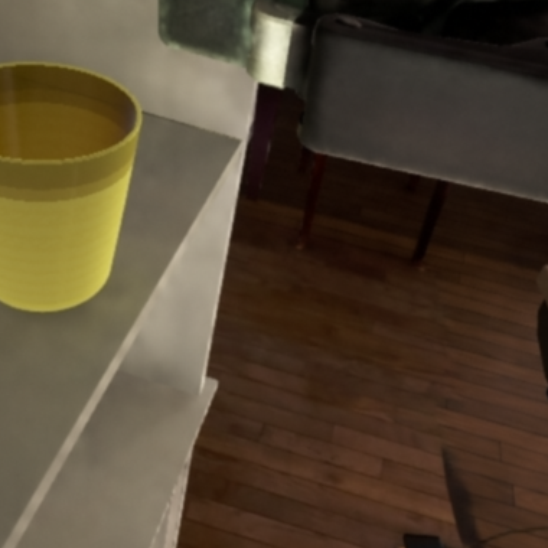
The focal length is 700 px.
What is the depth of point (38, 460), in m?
0.25
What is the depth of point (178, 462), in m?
0.55
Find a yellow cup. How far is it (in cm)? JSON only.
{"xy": [26, 172], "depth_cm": 24.2}
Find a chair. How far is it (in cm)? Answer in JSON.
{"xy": [439, 204], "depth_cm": 205.1}
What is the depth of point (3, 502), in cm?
23.5
